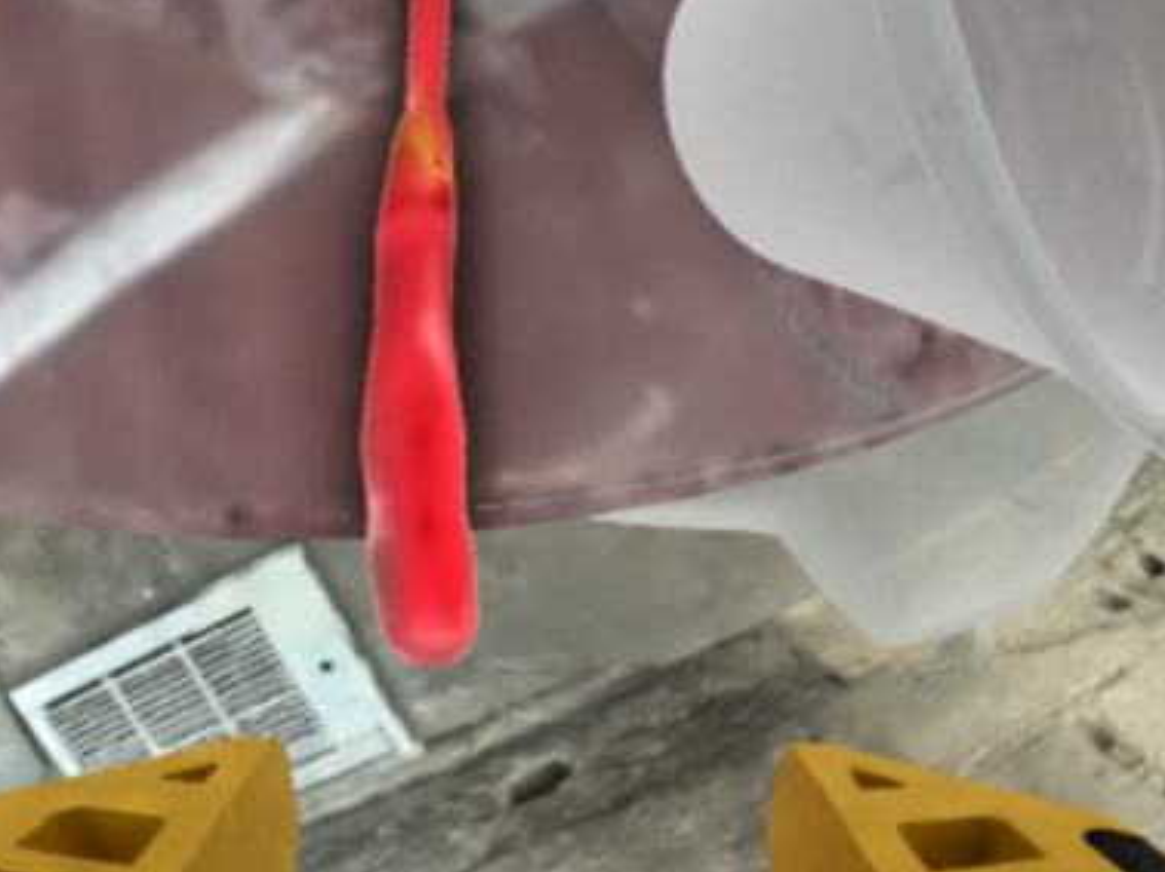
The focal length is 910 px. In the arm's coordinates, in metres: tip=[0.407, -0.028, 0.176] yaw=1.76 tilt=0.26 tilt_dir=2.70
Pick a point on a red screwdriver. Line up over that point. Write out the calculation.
Red screwdriver: at (399, 537)
Spot straight below the gripper: (462, 506)
Error right in the image: about -0.014 m
Error up in the image: about -0.004 m
Image right, in the arm's axes = (cos(yaw), sin(yaw)) = (cos(1.76), sin(1.76)) = (-0.188, 0.982)
Image up, in the arm's axes = (-sin(yaw), cos(yaw)) = (-0.982, -0.188)
Move = error right * image right + error up * image up = -0.014 * (-0.188, 0.982) + (-0.004) * (-0.982, -0.188) = (0.007, -0.013) m
Goal = tip + move = (0.407, -0.028) + (0.007, -0.013) = (0.414, -0.041) m
Distance to move = sqrt(0.007^2 + (-0.013)^2) = 0.015 m
Lined up before moving (within 0.02 m)? 0.015 < 0.02, so yes
